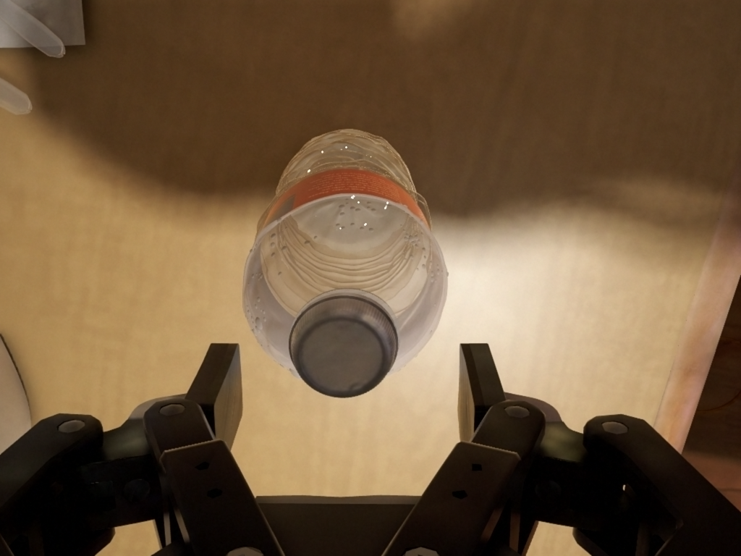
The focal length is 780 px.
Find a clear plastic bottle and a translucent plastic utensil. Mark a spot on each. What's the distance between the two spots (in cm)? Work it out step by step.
Clear plastic bottle: at (349, 192), depth ≈ 25.0 cm
Translucent plastic utensil: at (50, 46), depth ≈ 36.8 cm
Gap across the image ≈ 16.5 cm
Depth gap = 36.8 - 25.0 = 11.8 cm
Total distance = sqrt(gap across the image^2 + depth gap^2) = sqrt(16.5^2 + 11.8^2) = 20.3 cm
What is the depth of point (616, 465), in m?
0.147
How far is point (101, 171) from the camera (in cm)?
39.3
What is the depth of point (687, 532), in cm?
12.4
